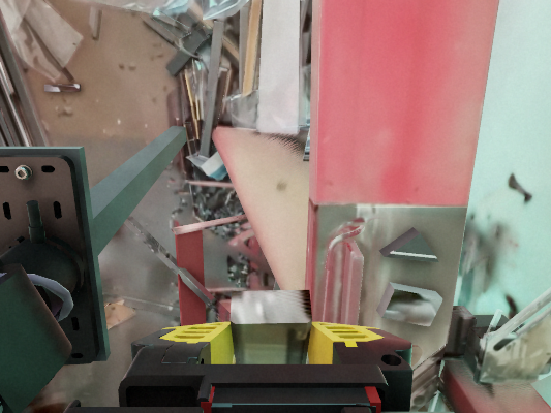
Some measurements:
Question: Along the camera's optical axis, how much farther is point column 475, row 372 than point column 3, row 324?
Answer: 19.9cm

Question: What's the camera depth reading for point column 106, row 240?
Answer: 46.0cm

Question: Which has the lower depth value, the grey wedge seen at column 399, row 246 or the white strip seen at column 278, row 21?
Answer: the grey wedge

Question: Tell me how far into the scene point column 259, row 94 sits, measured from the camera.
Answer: 107.6cm

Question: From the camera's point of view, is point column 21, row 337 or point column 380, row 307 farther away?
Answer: point column 380, row 307

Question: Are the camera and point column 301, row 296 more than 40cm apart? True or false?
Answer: false

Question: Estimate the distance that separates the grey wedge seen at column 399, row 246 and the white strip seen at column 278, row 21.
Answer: 80.7cm

